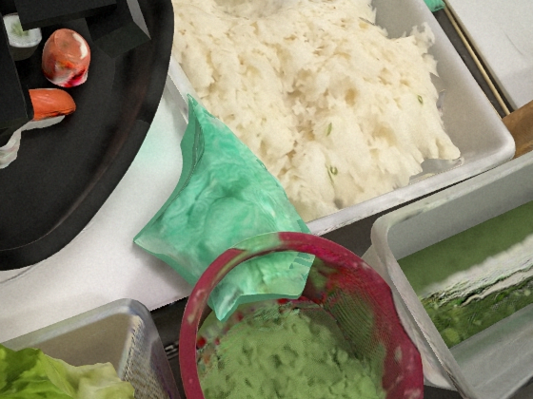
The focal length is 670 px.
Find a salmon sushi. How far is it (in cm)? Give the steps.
Position in the image: (75, 57)
Edges: (61, 86), (70, 30)
Apparent span = sqrt((70 - 61)**2 + (86 - 30)**2) = 57 px
Physical span ~ 4.4 cm
Depth = focal length * physical span / apparent span = 670 * 4.4 / 57 = 51.7 cm
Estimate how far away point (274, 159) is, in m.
0.585
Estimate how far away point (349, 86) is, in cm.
60.7
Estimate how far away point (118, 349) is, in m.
0.479
